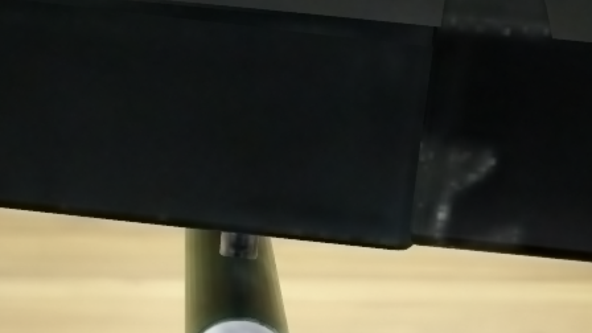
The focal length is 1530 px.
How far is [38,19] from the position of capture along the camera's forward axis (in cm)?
17.0

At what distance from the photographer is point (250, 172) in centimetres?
17.6

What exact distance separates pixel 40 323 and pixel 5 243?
1.03 inches

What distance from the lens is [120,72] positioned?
17.2cm

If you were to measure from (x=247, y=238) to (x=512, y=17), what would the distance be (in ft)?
0.215

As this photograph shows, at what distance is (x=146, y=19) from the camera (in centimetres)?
17.1

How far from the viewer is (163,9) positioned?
171 mm

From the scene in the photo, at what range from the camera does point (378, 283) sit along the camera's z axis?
45.2 centimetres

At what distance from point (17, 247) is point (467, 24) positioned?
0.289 metres

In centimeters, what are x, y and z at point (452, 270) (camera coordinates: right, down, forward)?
(4.6, 3.1, 45.3)

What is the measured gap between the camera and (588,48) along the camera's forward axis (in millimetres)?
175

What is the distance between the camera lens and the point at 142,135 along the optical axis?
0.174 meters

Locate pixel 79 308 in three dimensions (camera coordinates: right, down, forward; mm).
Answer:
(-64, 42, 448)

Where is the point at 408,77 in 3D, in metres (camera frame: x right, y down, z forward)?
(0.013, -0.010, 0.174)

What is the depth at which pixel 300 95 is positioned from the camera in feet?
0.571
